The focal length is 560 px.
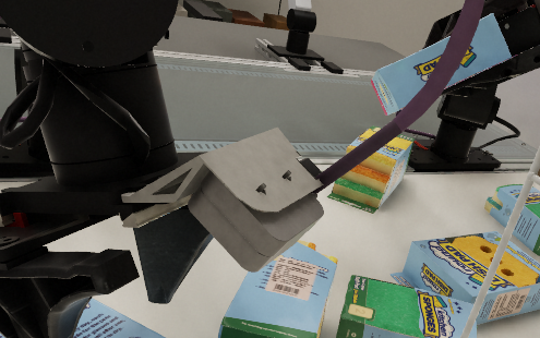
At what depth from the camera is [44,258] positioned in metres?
0.25

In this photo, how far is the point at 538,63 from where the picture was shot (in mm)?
564

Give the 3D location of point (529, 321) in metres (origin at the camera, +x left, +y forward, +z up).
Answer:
(-0.276, 0.549, -0.161)

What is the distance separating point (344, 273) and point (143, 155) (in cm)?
37.1

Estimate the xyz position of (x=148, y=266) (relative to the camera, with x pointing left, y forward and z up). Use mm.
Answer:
(76, 368, -64)

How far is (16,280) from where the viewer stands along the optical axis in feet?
0.89

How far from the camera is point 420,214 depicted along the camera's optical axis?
0.75 m

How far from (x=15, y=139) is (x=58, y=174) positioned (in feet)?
0.18

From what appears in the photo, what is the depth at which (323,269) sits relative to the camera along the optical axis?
0.45 meters

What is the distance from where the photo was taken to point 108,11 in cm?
19.4

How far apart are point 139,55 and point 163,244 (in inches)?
7.11

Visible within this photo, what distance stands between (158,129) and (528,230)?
59.0cm

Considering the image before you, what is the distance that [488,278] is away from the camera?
260 mm

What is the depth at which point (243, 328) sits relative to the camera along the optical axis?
376mm

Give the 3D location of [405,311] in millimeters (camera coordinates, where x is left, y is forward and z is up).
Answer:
(-115, 454, -121)

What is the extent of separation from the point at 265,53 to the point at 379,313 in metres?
1.16

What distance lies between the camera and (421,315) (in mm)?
453
